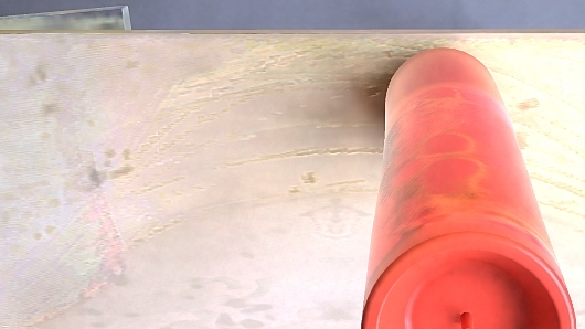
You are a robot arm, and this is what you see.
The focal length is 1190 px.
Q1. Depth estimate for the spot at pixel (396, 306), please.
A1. approximately 8.3 inches

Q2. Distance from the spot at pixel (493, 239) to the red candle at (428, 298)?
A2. approximately 0.8 inches

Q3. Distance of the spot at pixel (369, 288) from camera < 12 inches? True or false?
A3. true

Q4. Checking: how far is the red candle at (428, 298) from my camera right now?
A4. approximately 8.4 inches

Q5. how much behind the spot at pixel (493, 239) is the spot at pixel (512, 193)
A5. approximately 1.3 inches

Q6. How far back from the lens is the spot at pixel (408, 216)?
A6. approximately 8.7 inches

